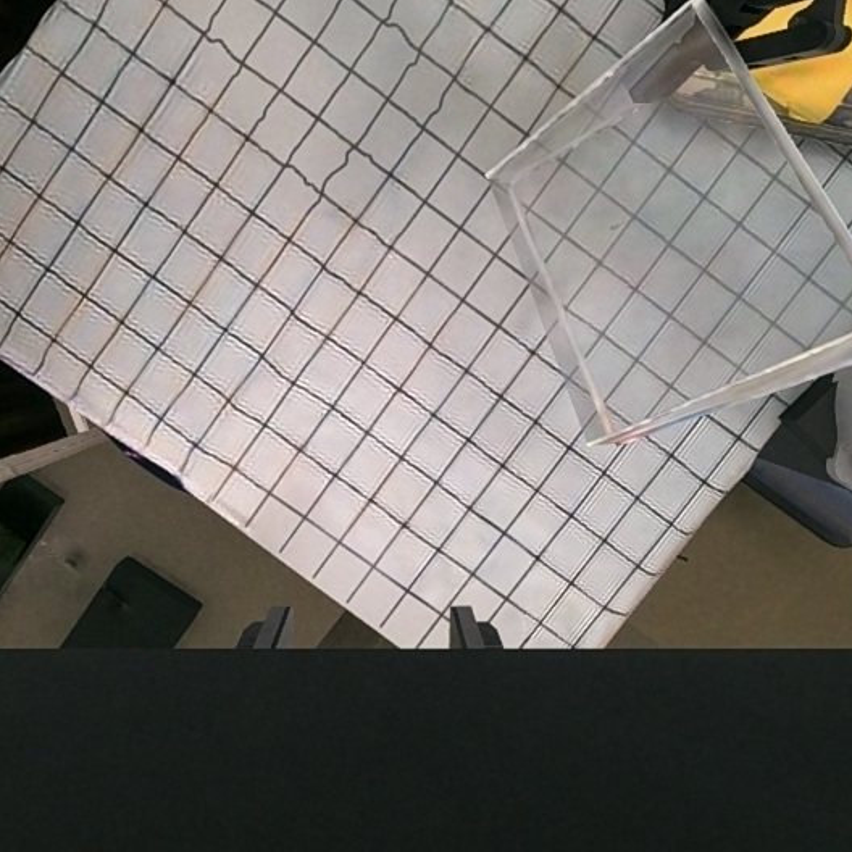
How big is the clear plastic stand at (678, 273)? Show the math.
True span: about 19.9 cm
Edges: (571, 101), (756, 398)
Apparent span = sqrt((756 - 571)^2 + (398 - 101)^2) = 350 px
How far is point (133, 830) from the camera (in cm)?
3.0
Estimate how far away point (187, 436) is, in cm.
53.4
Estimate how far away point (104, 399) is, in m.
0.530
